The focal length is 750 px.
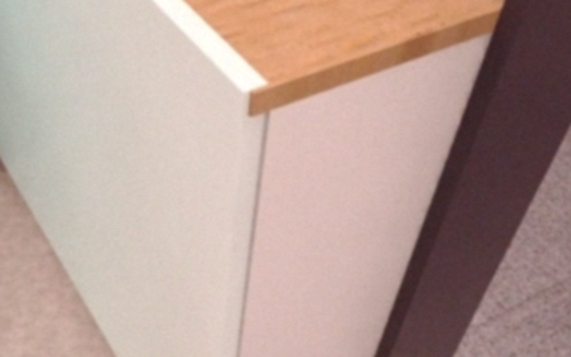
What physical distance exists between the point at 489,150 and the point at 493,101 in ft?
0.132

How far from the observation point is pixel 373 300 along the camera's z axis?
1.612ft

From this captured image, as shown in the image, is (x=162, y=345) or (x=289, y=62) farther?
(x=162, y=345)

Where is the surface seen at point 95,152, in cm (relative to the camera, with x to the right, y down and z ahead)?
(-12.7, -1.8, 48.9)

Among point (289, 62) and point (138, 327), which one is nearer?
point (289, 62)

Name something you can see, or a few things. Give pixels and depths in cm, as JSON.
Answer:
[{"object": "cupboard door", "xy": [131, 150], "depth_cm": 42.6}]

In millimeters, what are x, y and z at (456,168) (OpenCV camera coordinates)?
(90, -5, 410)

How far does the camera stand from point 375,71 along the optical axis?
12.83 inches

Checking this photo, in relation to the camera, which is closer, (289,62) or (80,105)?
(289,62)

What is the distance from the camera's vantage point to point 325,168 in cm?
35.5

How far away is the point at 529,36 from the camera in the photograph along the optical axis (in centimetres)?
35.6

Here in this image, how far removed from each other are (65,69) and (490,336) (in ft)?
1.650

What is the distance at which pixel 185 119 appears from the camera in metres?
0.345

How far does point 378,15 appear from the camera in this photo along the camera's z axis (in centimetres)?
33.7

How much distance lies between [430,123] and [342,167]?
55 mm

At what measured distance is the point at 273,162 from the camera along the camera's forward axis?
0.327 metres

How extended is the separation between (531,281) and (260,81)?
611 mm

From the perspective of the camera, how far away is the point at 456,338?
59.0 centimetres
